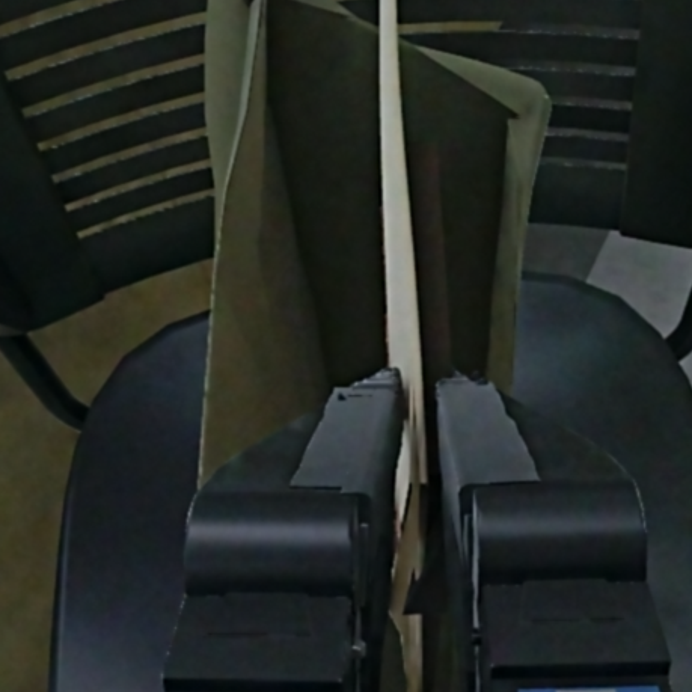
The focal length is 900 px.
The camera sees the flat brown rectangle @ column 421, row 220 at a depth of 172 millimeters.
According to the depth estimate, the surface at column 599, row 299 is 702 millimeters from the camera.
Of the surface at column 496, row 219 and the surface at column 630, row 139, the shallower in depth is the surface at column 496, row 219.
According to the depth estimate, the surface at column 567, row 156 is 605 millimeters from the camera.
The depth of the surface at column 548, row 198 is 641 millimeters.
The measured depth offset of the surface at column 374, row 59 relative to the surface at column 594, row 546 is 202 millimeters.
